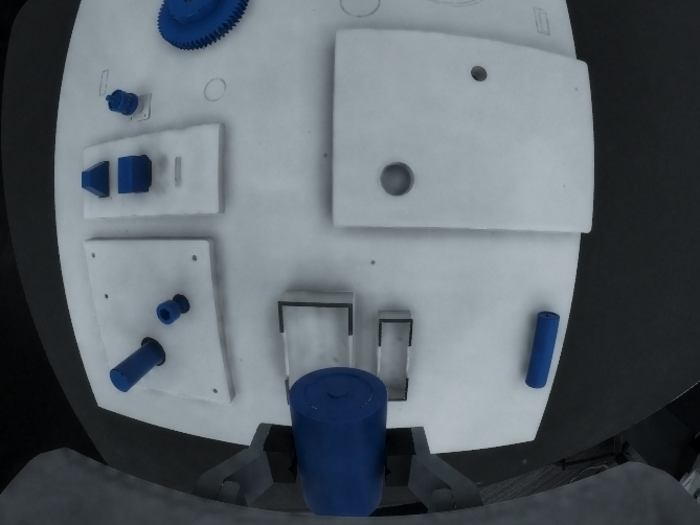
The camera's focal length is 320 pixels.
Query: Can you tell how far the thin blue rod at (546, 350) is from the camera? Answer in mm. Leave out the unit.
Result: 168
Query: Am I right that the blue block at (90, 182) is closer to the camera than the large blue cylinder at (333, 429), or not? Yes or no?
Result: No.
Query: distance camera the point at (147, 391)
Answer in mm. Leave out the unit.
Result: 209
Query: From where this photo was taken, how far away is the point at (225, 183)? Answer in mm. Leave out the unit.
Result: 172
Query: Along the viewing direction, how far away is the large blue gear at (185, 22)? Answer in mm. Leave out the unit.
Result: 139
